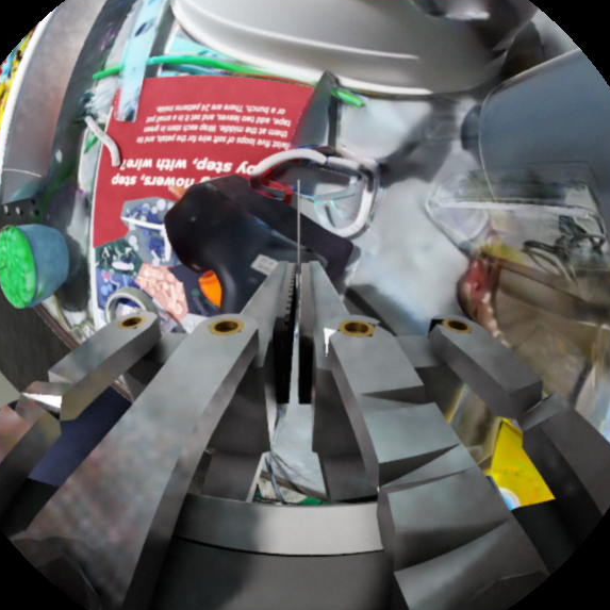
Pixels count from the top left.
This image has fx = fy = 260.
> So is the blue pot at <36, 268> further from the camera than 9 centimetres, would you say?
Yes
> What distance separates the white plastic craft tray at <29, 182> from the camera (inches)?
4.6
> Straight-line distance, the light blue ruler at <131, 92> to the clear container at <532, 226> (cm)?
25.7
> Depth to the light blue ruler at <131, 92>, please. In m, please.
0.114
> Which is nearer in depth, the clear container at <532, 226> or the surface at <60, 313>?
clear container at <532, 226>
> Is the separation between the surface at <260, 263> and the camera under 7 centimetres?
No
